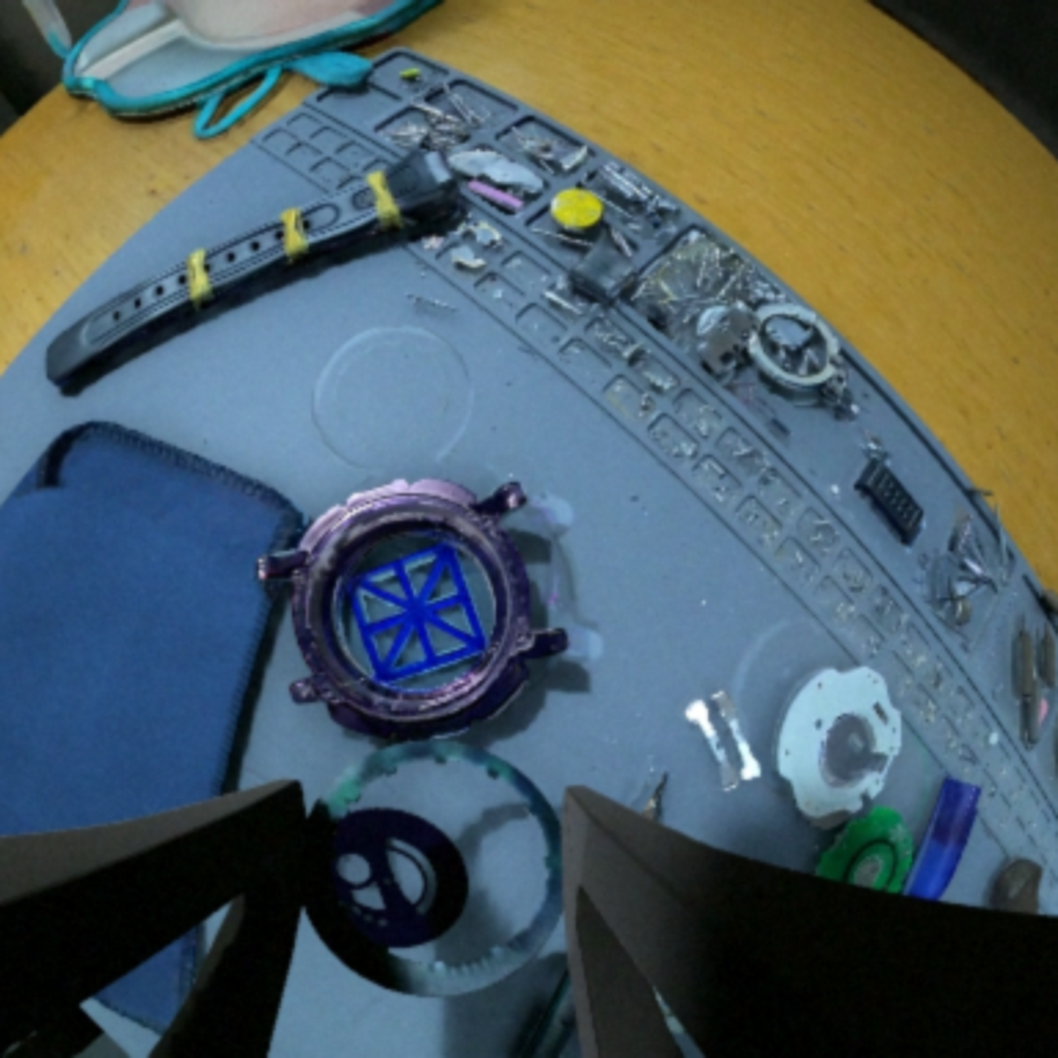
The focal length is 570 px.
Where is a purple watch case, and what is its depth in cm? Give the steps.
Position in the image: (433, 624)
Edge pixels: (377, 487), (449, 735)
Apparent size = sqrt((449 - 377)**2 + (735 - 487)**2) = 258 px
True size ~ 5.3 cm
Distance = focal length * true size / apparent size = 570 * 5.3 / 258 = 11.7 cm
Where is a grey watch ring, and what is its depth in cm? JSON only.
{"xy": [354, 778], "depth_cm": 7.5}
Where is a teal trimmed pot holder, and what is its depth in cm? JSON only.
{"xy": [144, 56], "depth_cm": 16.6}
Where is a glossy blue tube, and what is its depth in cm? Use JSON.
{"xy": [938, 869], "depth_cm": 9.8}
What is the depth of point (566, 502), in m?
0.131
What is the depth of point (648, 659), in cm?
12.4
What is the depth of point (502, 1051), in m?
0.106
